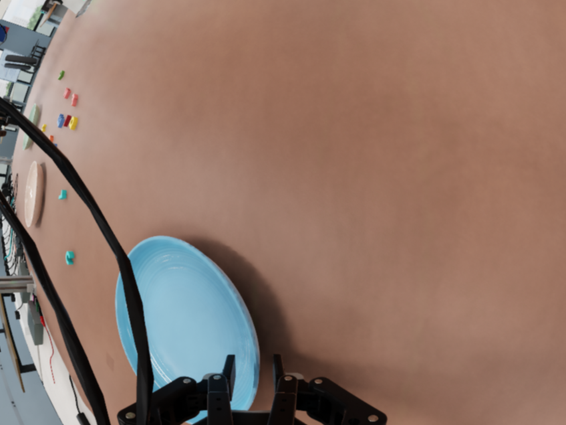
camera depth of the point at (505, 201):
134 millimetres
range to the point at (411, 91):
164 millimetres
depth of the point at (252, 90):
223 millimetres
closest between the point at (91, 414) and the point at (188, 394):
the point at (188, 394)
